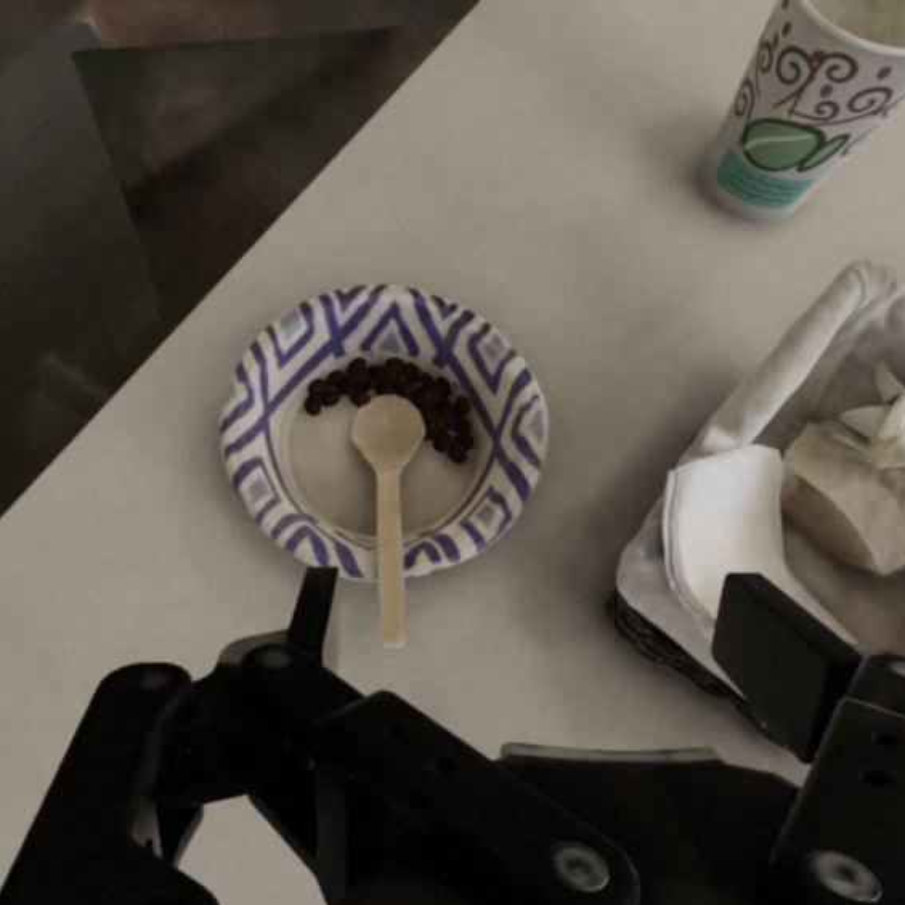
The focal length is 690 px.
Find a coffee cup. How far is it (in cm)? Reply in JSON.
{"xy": [867, 45], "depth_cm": 29.5}
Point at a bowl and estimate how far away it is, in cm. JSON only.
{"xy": [280, 478], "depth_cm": 33.2}
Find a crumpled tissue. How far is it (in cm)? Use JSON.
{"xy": [892, 485], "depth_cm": 30.4}
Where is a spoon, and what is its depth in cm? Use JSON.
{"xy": [389, 458], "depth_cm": 34.0}
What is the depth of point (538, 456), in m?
0.313
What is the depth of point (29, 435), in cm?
116.2
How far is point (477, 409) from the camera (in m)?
0.351
